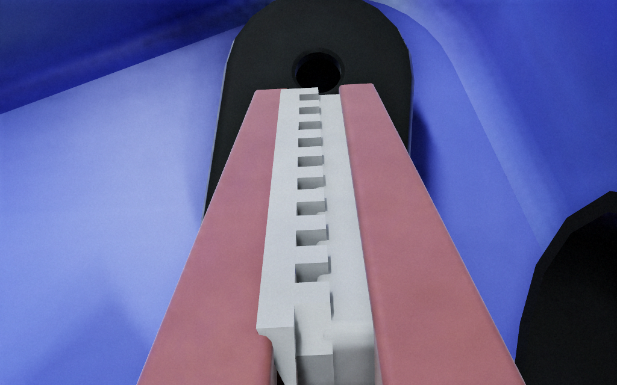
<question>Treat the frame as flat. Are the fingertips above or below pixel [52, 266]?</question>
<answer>above</answer>
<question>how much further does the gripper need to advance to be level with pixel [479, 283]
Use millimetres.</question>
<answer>~14 millimetres</answer>
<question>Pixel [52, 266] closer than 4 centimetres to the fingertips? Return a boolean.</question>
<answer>false</answer>
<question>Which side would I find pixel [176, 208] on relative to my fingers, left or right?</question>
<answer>left</answer>
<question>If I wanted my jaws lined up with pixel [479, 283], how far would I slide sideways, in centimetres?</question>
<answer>2.5 centimetres right</answer>
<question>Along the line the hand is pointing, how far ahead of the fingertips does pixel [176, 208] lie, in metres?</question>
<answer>~0.023 metres</answer>
